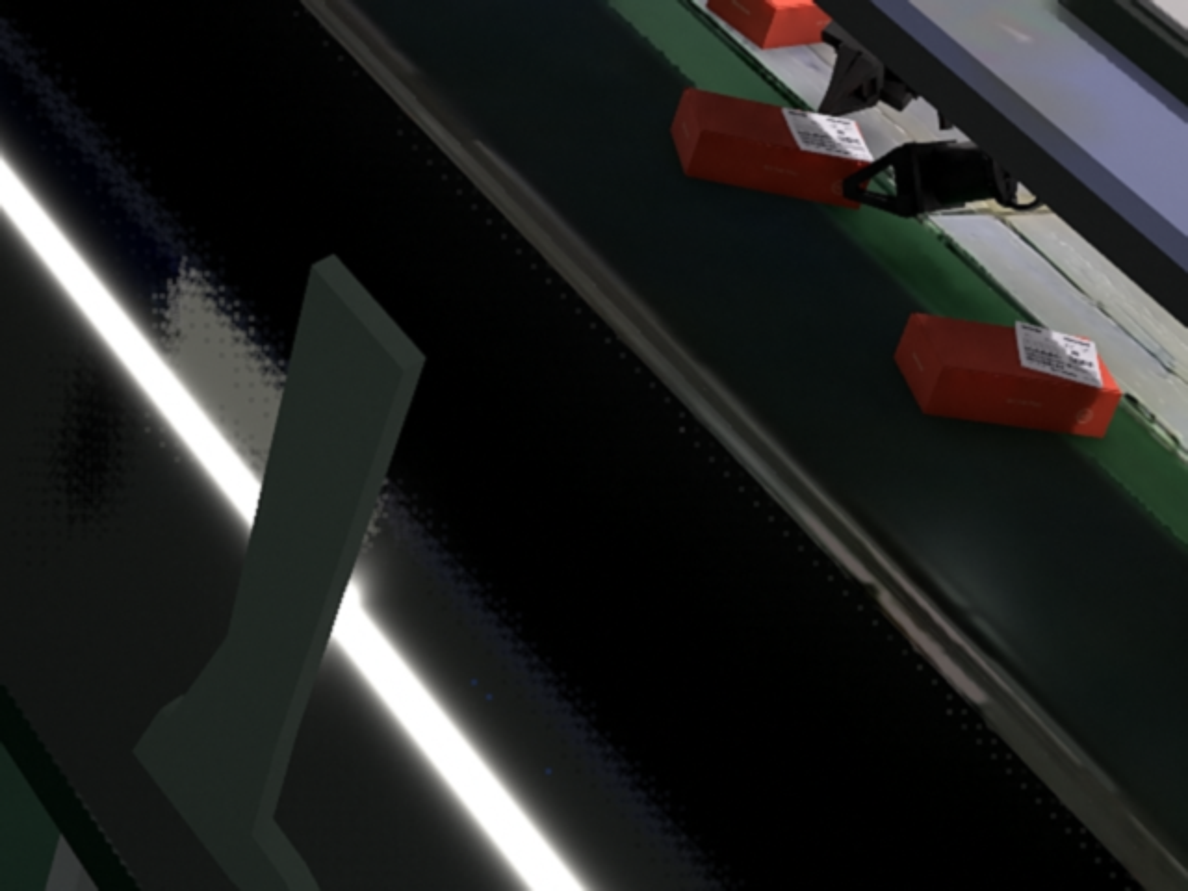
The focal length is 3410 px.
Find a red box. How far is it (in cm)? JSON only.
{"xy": [942, 396], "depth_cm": 298.4}
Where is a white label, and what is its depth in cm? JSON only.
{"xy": [826, 130], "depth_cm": 329.8}
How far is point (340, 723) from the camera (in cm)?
235.1
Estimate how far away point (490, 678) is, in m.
2.45
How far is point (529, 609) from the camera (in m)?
2.54
